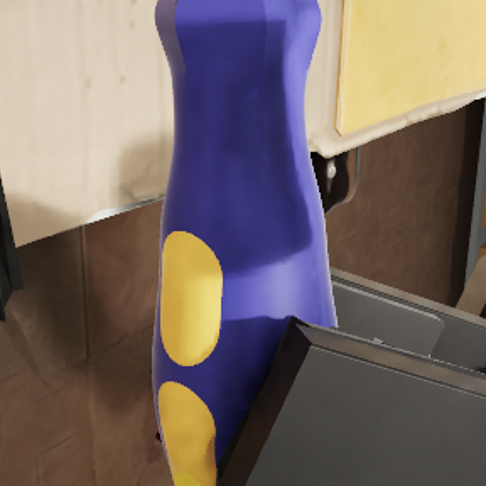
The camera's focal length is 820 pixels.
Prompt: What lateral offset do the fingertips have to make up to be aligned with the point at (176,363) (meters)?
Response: 0.013 meters to the left to line up with the point at (176,363).

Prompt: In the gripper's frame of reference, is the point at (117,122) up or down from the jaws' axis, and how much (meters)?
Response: In the tool frame, the vertical correction needed to align with the point at (117,122) is 0.053 meters down.

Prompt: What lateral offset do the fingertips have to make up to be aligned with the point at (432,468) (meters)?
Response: 0.022 meters to the right to line up with the point at (432,468).

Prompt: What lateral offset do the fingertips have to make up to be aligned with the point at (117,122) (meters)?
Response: 0.050 meters to the left to line up with the point at (117,122).

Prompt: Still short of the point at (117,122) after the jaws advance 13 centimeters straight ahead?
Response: Yes.

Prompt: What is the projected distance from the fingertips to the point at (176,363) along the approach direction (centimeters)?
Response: I'd say 1.6 centimeters.

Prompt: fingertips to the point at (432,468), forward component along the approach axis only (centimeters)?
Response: 0.9 centimeters more.

